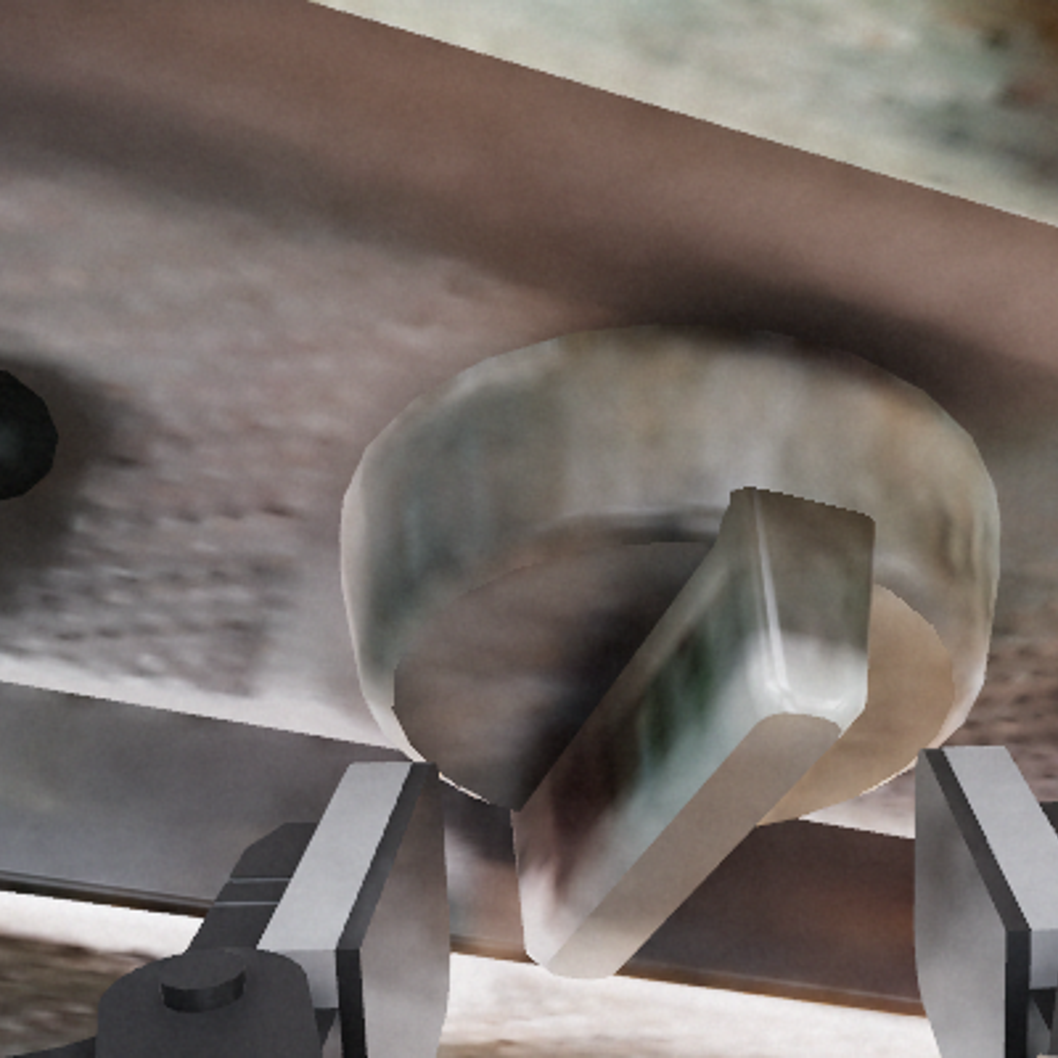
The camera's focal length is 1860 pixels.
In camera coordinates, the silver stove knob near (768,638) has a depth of 14.3cm.
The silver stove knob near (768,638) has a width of 6.0cm.
